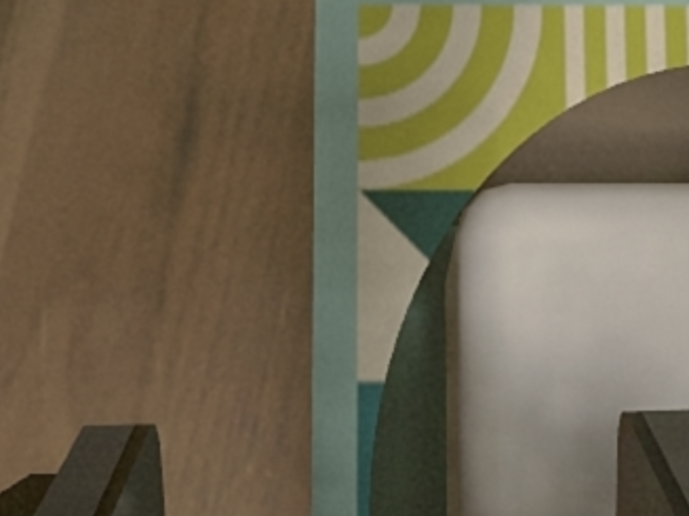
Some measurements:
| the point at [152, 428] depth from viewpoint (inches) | 6.0 |
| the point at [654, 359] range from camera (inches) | 8.8 |
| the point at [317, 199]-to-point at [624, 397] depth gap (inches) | 2.2 |
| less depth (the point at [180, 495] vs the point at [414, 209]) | point at [414, 209] |
